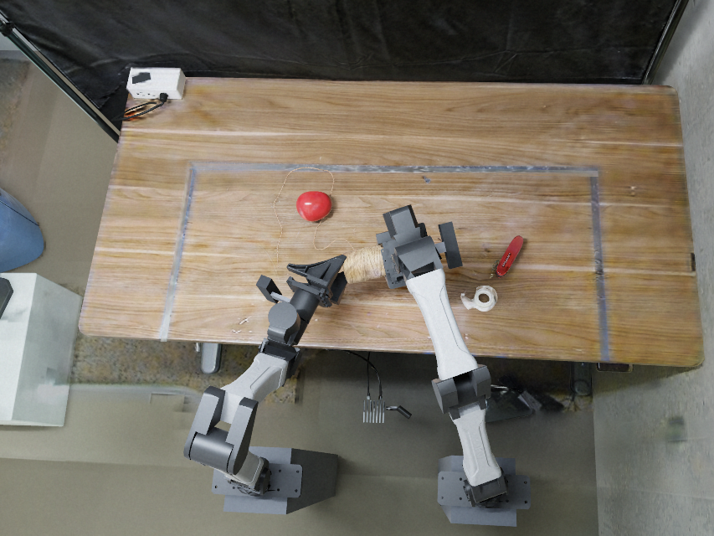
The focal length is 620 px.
From the camera, how far is the tape roll at pixel column 480, row 305 (feet)? Approx. 4.7 ft.
The spot at pixel column 88, row 53 is how far from the camera (feet)? Approx. 5.4 ft.
Is the spot at pixel column 315, row 529 located more distant from the camera compared to the white power strip box at pixel column 148, row 85? Yes.
What's the distance from my viewpoint to the red swiss knife at pixel column 505, row 260 (feet)? Approx. 4.8 ft.
What distance separates the spot at pixel column 104, row 470 from the camera (feet)? Approx. 7.5 ft.
